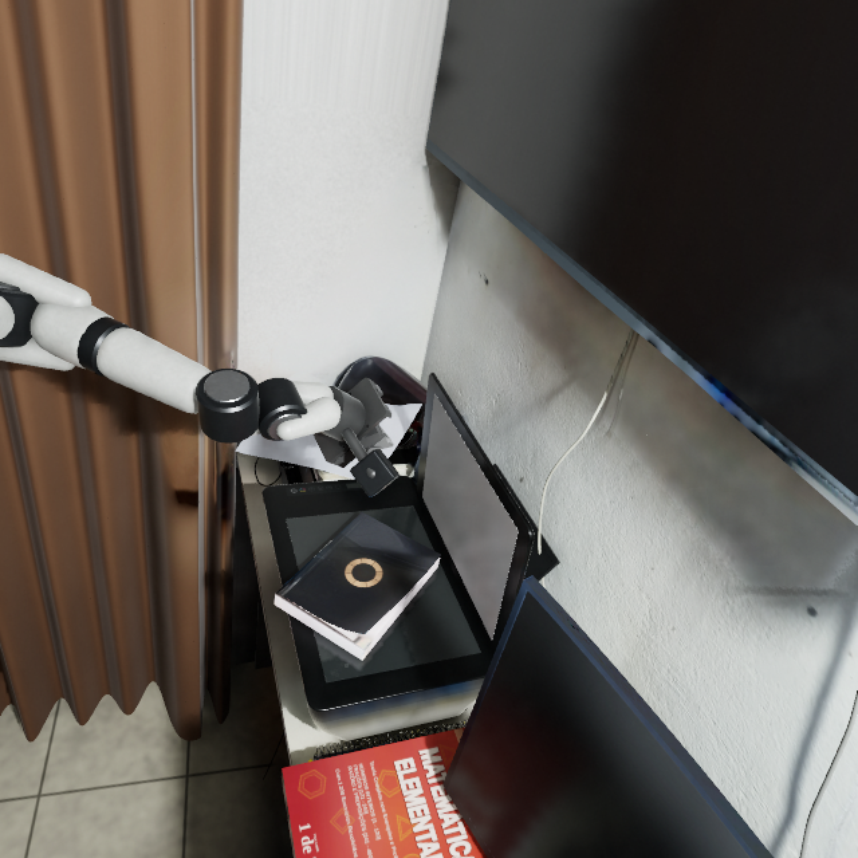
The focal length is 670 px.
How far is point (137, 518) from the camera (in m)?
1.46
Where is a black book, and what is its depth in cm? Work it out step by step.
Position in the image: (373, 597)
Edge pixels: (321, 549), (400, 613)
Size in the image = √((400 − 321)² + (613 − 549)²) = 102 px
Actual size ≈ 15.6 cm
Depth = focal length × actual size / size in the image = 670 × 15.6 / 102 = 102.5 cm
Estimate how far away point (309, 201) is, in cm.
120.7
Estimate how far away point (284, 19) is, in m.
1.03
